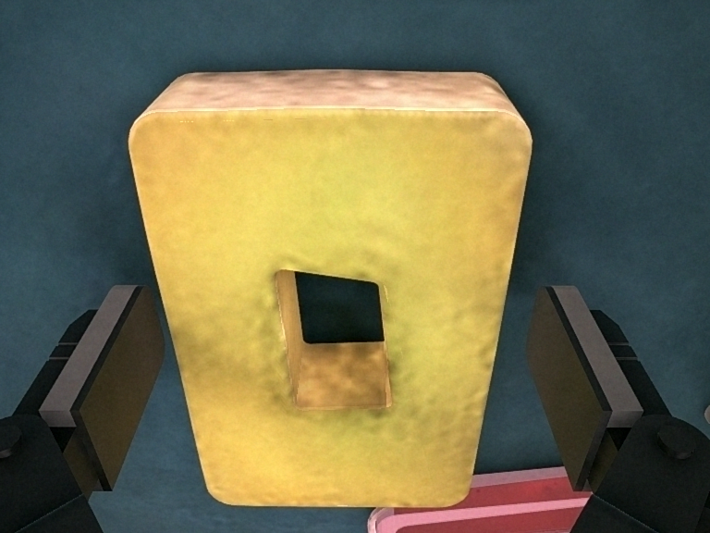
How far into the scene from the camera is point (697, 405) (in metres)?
0.165

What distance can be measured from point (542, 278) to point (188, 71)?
94mm

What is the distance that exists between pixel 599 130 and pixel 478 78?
31mm

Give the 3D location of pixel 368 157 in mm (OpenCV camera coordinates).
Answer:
(2, -19, 96)

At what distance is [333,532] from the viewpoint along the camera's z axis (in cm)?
20.4

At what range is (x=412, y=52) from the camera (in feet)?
0.362

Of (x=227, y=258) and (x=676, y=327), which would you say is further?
(x=676, y=327)

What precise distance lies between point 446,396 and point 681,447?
53mm

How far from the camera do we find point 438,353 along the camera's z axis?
121mm

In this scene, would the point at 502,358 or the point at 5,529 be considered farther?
the point at 502,358

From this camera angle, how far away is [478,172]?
0.320 ft

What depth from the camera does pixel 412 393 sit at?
5.04 inches

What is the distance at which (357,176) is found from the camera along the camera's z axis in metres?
0.098

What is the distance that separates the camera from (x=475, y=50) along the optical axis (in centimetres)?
11.0

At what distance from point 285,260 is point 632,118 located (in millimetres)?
78

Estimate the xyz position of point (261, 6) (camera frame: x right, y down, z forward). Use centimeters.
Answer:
(-1.8, -4.9, 10.6)

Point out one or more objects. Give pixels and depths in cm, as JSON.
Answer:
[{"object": "yellow sponge block", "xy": [340, 152], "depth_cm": 9.6}]

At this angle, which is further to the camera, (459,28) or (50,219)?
(50,219)
